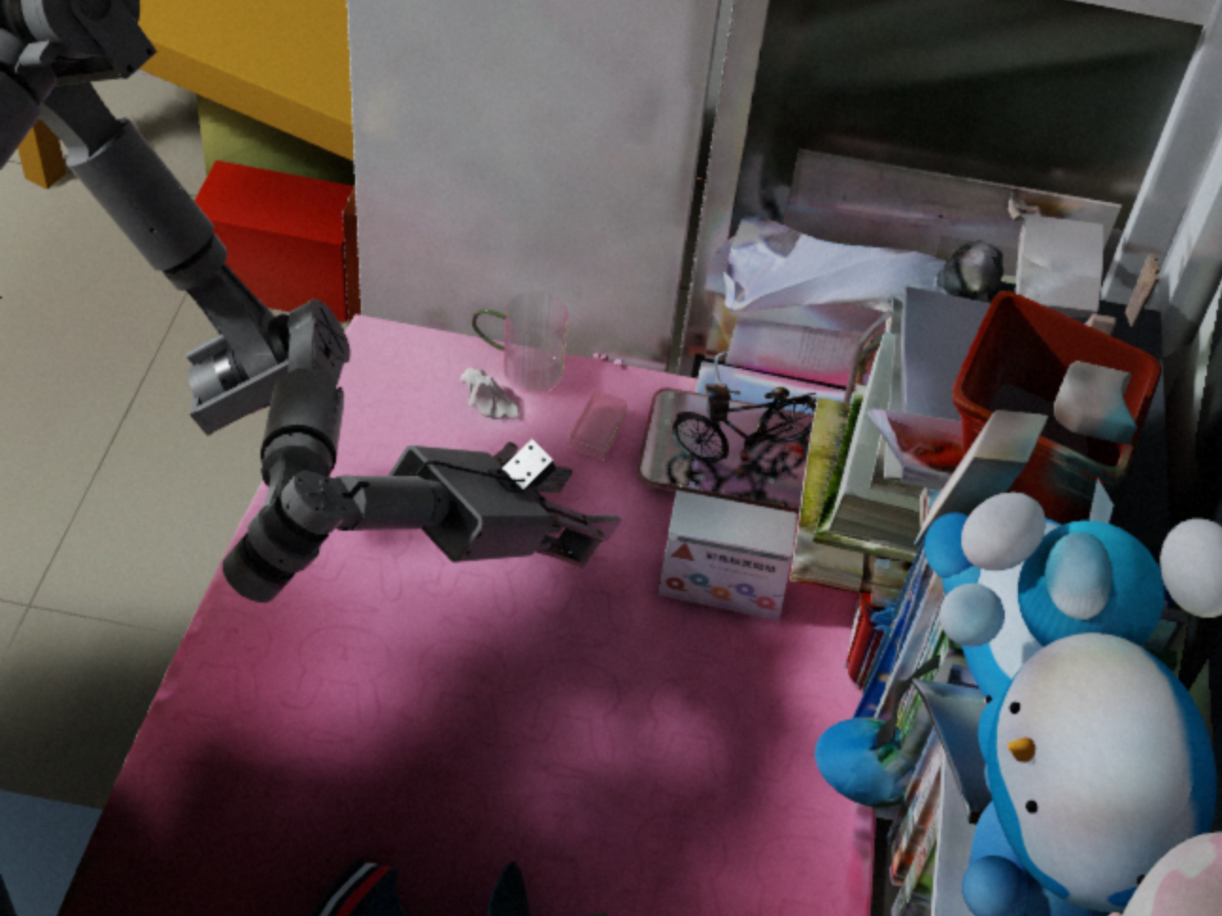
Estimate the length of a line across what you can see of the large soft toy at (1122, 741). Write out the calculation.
True span ≈ 14.2 cm
Edge pixels: (1010, 845), (1184, 686)
Span in the image = √((1184 - 1010)² + (845 - 686)²) = 236 px
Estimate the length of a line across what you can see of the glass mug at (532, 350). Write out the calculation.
True span ≈ 9.9 cm
Edge pixels: (511, 298), (549, 388)
Span in the image = √((549 - 511)² + (388 - 298)²) = 98 px
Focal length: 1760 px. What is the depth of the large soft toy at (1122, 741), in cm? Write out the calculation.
Depth = focal length × true span / span in the image = 1760 × 14.2 / 236 = 105.9 cm
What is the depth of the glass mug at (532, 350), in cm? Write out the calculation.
Depth = focal length × true span / span in the image = 1760 × 9.9 / 98 = 177.8 cm
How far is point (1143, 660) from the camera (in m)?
1.066
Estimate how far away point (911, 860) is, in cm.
141.0
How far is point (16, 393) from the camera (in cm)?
257.9
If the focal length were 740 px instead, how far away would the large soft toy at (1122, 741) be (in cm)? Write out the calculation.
Depth = focal length × true span / span in the image = 740 × 14.2 / 236 = 44.5 cm
